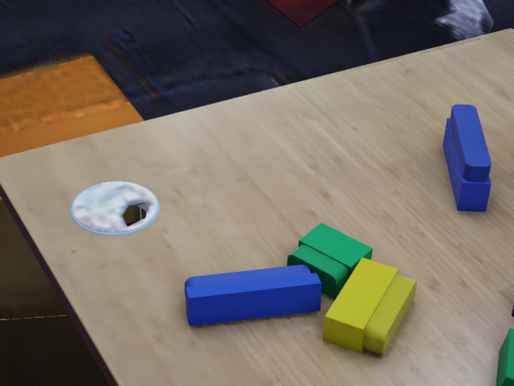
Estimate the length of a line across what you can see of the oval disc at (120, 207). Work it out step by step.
Real size ~ 8.8 cm
Opposite edges: (73, 207), (156, 207)
Size in the image = 156 - 73 = 83 px
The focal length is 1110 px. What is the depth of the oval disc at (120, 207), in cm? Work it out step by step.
Depth = focal length * real size / size in the image = 1110 * 8.8 / 83 = 117.7 cm
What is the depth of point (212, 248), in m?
1.14
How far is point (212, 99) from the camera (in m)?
2.84
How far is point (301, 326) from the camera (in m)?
1.05
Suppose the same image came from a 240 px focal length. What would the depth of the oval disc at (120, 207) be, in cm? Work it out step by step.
Depth = focal length * real size / size in the image = 240 * 8.8 / 83 = 25.4 cm
